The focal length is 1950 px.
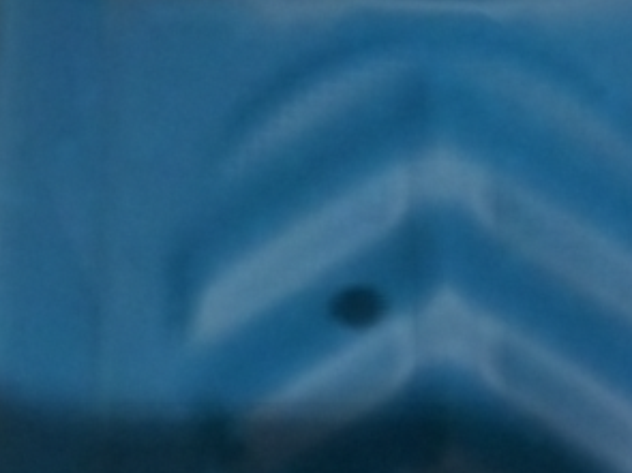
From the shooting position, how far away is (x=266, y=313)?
11.1 centimetres

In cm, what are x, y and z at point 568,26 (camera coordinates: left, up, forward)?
(-1.5, 1.3, 12.0)

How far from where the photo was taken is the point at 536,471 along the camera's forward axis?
0.351 feet

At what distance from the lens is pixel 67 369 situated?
0.109 m

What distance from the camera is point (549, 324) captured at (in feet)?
0.363

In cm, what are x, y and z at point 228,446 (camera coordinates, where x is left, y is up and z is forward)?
(0.5, -1.2, 10.8)

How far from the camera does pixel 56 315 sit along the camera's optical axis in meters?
0.109

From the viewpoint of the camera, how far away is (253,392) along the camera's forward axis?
108mm

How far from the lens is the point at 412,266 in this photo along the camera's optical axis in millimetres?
112

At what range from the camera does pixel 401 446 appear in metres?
0.107

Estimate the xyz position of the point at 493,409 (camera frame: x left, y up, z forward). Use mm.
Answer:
(-10, -10, 109)

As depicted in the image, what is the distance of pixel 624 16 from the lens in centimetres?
12.1
